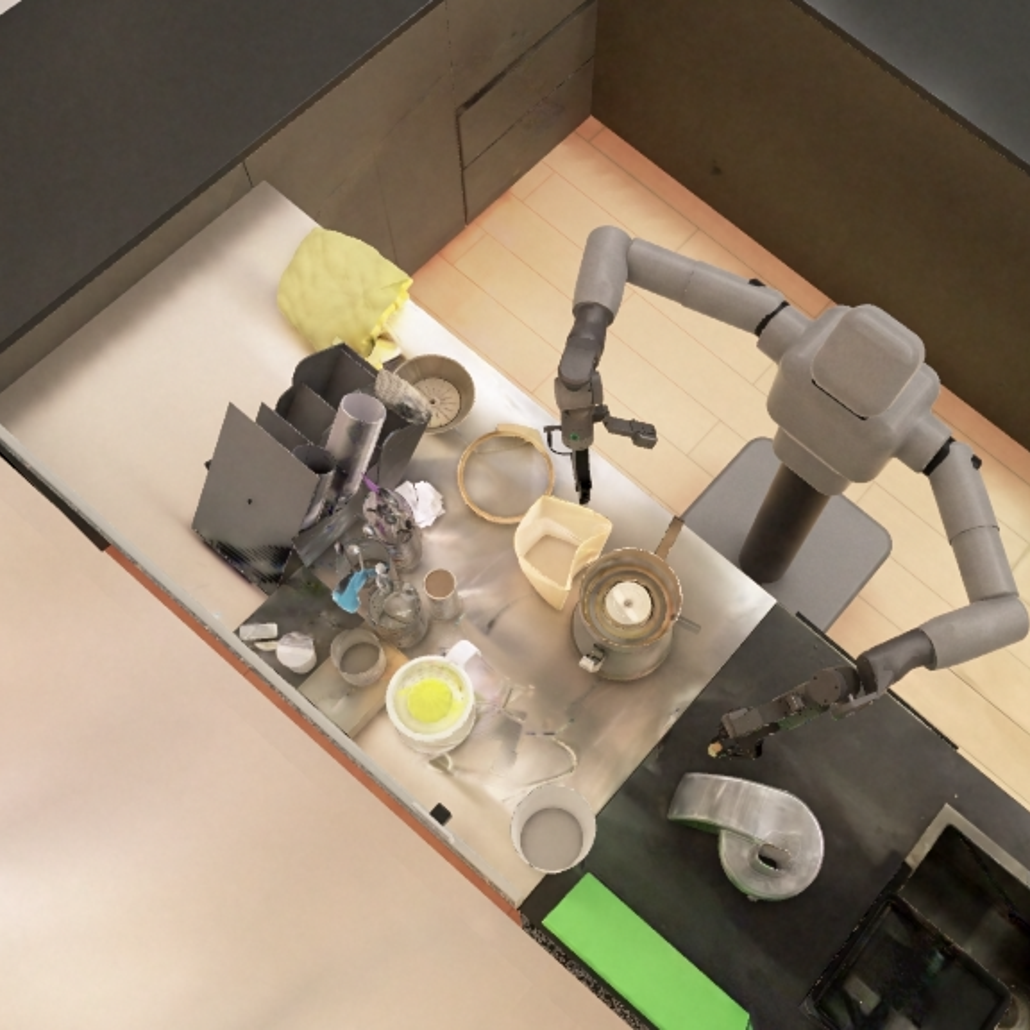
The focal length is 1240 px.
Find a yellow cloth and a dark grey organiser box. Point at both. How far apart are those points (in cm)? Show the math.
Yellow cloth: pixel (349, 294), depth ≈ 261.2 cm
Dark grey organiser box: pixel (372, 421), depth ≈ 235.0 cm
Offset in the image plane ≈ 30.8 cm
Depth offset = 261.2 - 235.0 = 26.2 cm
Distance = √(offset in the image plane² + depth offset²) = √(30.8² + 26.2²) = 40.4 cm
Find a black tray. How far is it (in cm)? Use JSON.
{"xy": [921, 973], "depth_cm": 231.8}
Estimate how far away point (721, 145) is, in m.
3.586
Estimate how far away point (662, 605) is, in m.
2.343
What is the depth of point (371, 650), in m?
2.362
